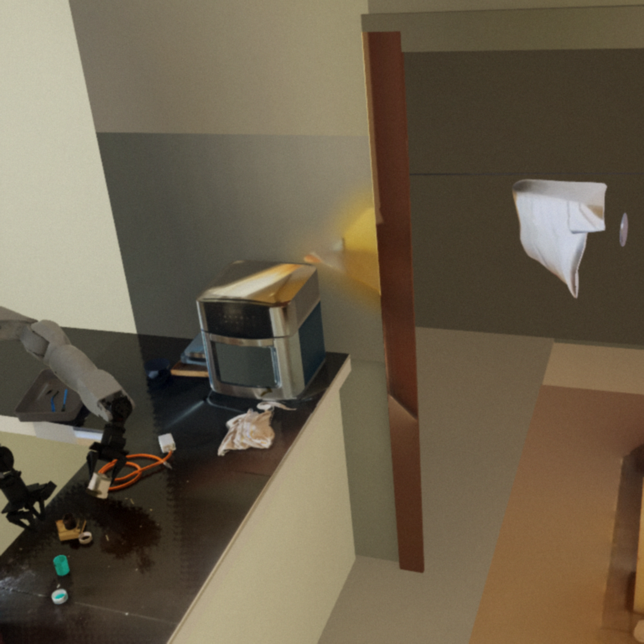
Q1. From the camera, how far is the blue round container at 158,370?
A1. 3.44 meters

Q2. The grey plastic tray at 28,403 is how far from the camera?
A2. 3.31 meters

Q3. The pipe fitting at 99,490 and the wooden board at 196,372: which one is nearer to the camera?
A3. the pipe fitting

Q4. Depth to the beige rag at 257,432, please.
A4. 3.02 meters

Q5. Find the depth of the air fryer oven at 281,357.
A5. 3.09 meters

